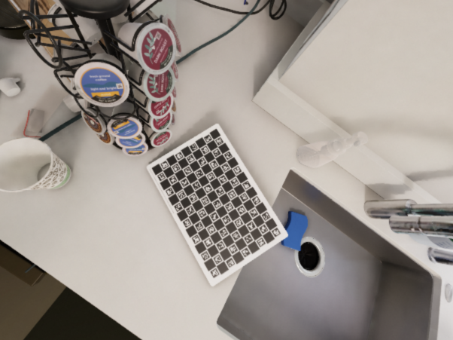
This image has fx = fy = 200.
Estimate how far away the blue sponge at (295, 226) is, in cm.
66.5
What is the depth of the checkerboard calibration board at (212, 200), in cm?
44.4
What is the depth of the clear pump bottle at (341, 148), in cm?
50.6
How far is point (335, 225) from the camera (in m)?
0.721
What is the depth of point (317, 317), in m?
0.629
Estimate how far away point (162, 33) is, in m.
0.205
